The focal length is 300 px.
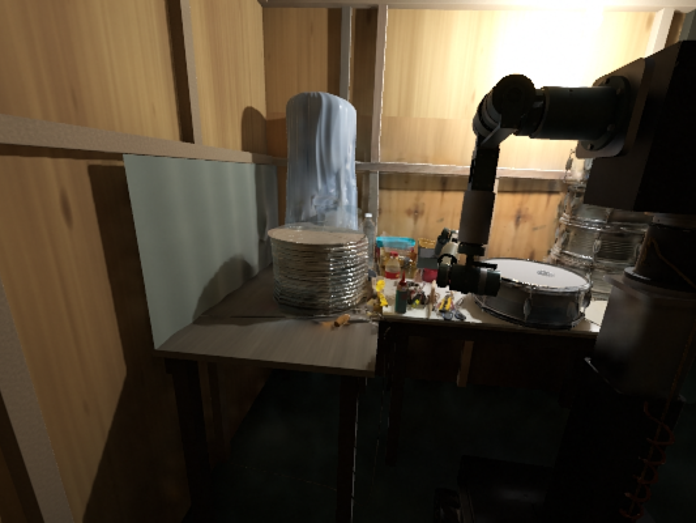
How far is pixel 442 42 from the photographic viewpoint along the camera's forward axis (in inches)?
55.01

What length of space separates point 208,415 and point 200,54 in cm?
132.7

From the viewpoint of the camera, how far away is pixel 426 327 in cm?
110.8

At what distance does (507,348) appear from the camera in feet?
5.819

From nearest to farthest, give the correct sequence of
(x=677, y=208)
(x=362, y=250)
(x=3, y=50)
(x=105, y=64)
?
(x=677, y=208) → (x=3, y=50) → (x=105, y=64) → (x=362, y=250)

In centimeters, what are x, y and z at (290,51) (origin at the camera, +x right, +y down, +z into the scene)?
(-27.0, -101.9, 149.7)

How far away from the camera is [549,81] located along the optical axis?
4.535 ft

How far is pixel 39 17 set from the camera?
592mm

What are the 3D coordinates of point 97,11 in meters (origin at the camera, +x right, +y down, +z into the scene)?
(-0.542, -0.546, 0.696)

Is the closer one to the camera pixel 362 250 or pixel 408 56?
pixel 362 250

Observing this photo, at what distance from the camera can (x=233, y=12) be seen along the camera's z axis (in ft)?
4.013

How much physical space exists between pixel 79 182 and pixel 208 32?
0.744 metres

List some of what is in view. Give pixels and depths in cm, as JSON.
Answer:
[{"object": "drum", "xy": [529, 293], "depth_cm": 97.1}, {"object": "translucent plastic cover", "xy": [319, 131], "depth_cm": 130.0}]

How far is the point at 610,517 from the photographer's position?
0.711 meters

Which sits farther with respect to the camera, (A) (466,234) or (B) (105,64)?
(B) (105,64)

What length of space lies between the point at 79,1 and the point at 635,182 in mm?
1143

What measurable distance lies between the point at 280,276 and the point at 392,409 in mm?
718

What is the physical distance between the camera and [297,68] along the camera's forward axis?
1514 mm
